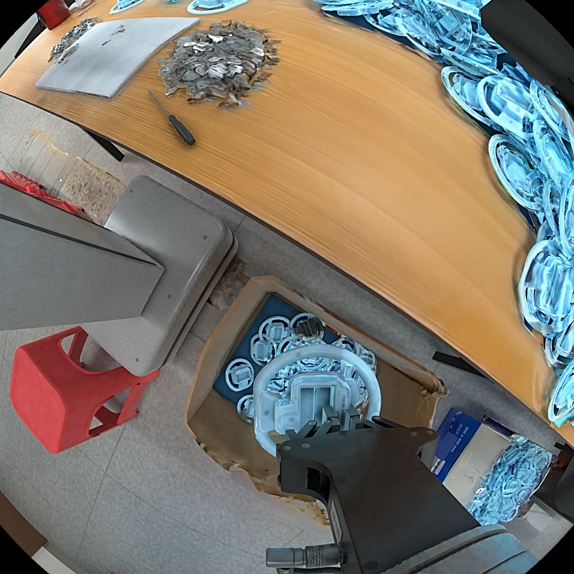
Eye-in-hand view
(1) Depth of the pale blue wheel-shaped component @ (x=284, y=412) from the viewer? In inches, please. No need to be exact. Write numbers in words.
Solution: Seven inches.
(2) When you look at this photo, can you tell me which of the two, the pale blue housing @ (x=243, y=373) or the small screwdriver @ (x=174, y=120), is positioned farther away from the camera that took it?
Solution: The pale blue housing.
(3) What depth would a depth sensor at the camera report for the spot at pixel (x=170, y=268)? In inches, please. No need to be exact. Write numbers in words.
Solution: Twenty-five inches.
(4) The round blue component @ (x=493, y=482) is how far from the camera? In inches, please. No need to be exact. Write numbers in words.
Solution: Twenty inches.
(5) How far from the camera would you say the spot at pixel (x=71, y=218) is? In inches, please. No need to be exact. Write numbers in words.
Solution: Fifteen inches.
(6) Any idea how far the pale blue wheel-shaped component @ (x=284, y=412) is from the small screwdriver @ (x=174, y=120)? In inches, please. No need to be exact. Write numbers in words.
Solution: Eleven inches.
(7) What's nearer the camera in this picture, the spot at pixel (x=50, y=312) or the spot at pixel (x=502, y=114)?
Solution: The spot at pixel (x=502, y=114).
